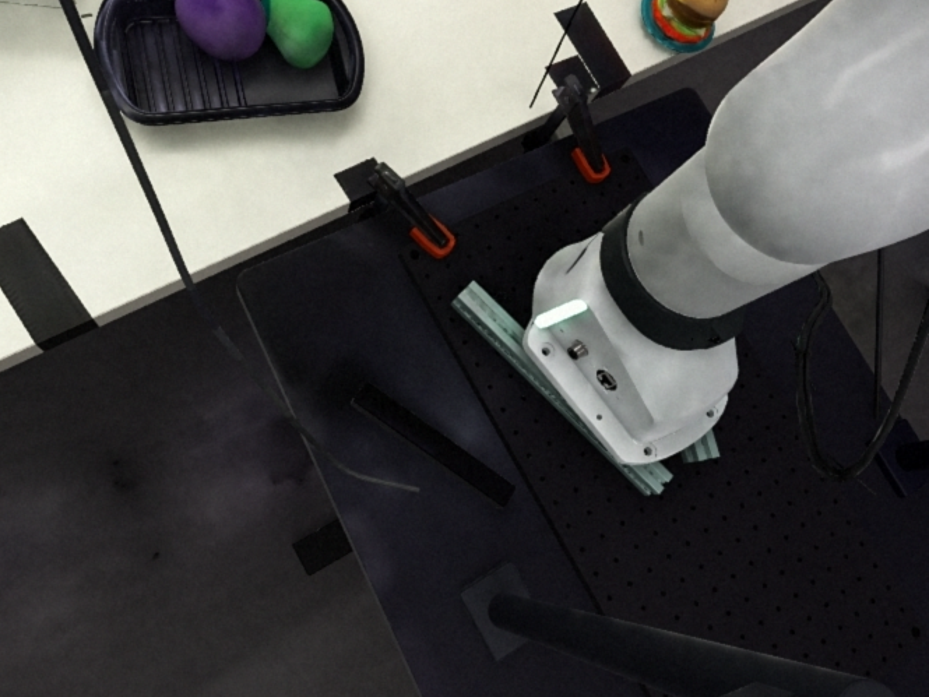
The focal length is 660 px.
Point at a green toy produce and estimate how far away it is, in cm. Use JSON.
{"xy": [299, 14], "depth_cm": 63.5}
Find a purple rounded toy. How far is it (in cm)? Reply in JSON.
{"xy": [229, 10], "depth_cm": 61.3}
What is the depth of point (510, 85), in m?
0.74
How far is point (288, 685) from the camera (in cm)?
126.5
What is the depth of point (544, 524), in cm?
63.9
